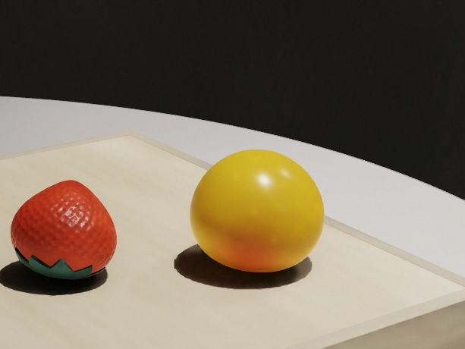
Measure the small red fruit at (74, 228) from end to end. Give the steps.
Real size ≈ 4.4 cm
Opposite edges: (17, 257), (108, 212)
Apparent size = √((108 - 17)² + (257 - 212)²) = 102 px
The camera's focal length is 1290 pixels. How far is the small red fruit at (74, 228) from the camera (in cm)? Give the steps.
Distance from the camera = focal length · real size / apparent size = 1290 · 4.4 / 102 = 55.6 cm
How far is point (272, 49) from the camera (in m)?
2.04
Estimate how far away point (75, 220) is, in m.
0.55
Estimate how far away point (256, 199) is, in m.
0.56
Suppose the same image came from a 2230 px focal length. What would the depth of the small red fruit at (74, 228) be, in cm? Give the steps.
Distance from the camera = focal length · real size / apparent size = 2230 · 4.4 / 102 = 96.2 cm
